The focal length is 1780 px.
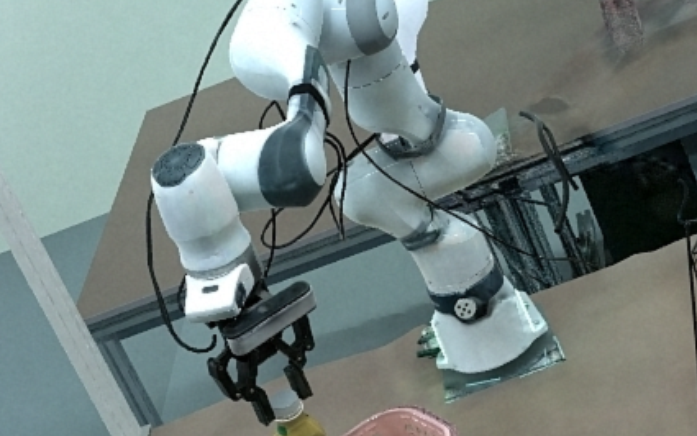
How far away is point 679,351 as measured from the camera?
8.665 ft

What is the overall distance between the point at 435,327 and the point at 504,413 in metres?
0.198

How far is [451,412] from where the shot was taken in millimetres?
2753

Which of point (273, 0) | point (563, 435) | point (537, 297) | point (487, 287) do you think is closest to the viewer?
point (273, 0)

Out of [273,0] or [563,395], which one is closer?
[273,0]

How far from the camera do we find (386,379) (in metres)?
2.935

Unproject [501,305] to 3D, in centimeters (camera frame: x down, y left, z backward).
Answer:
(13.7, -23.7, -276.1)

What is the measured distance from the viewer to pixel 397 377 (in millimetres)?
2924

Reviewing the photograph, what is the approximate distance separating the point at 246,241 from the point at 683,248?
1.055 m

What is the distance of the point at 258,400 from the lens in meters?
2.208

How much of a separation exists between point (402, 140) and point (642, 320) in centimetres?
47.7

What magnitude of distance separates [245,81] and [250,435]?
0.841 m

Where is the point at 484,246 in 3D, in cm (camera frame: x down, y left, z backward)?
(4.4, -21.1, -274.6)

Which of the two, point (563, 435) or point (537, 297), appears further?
point (537, 297)

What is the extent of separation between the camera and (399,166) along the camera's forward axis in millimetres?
2655

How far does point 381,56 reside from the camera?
2.550 meters

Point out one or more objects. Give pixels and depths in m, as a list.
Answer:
- yellow bottle [305,433]: 2.245 m

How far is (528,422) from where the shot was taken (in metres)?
2.636
